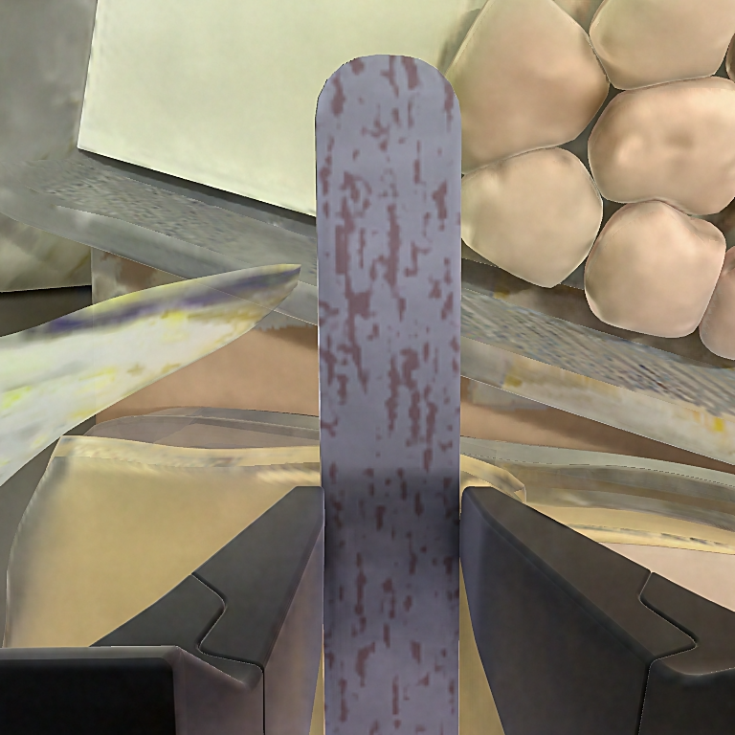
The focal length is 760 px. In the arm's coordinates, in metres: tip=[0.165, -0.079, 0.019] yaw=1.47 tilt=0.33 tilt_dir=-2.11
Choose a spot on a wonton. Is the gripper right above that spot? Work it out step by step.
Wonton: pixel (696, 165)
Spot straight below the gripper: (415, 467)
Error right in the image: about 0.050 m
Error up in the image: about 0.058 m
Image right, in the arm's axes = (cos(yaw), sin(yaw)) = (cos(1.47), sin(1.47)) = (0.101, 0.995)
Image up, in the arm's axes = (-sin(yaw), cos(yaw)) = (-0.995, 0.101)
Move = error right * image right + error up * image up = 0.050 * (0.101, 0.995) + 0.058 * (-0.995, 0.101) = (-0.053, 0.056) m
Target = tip + move = (0.165, -0.079) + (-0.053, 0.056) = (0.112, -0.023) m
Length of the move = sqrt((-0.053)^2 + 0.056^2) = 0.077 m
Lined up (within 0.02 m)? 0.077 >= 0.02, so no
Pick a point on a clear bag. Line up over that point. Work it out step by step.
Clear bag: pixel (34, 405)
Spot straight below the gripper: (415, 467)
Error right in the image: about -0.077 m
Error up in the image: about 0.006 m
Image right, in the arm's axes = (cos(yaw), sin(yaw)) = (cos(1.47), sin(1.47)) = (0.101, 0.995)
Image up, in the arm's axes = (-sin(yaw), cos(yaw)) = (-0.995, 0.101)
Move = error right * image right + error up * image up = -0.077 * (0.101, 0.995) + 0.006 * (-0.995, 0.101) = (-0.014, -0.076) m
Target = tip + move = (0.165, -0.079) + (-0.014, -0.076) = (0.151, -0.155) m
Length of the move = sqrt((-0.014)^2 + (-0.076)^2) = 0.077 m
Lined up before the move (within 0.02 m)? 0.077 >= 0.02, so no
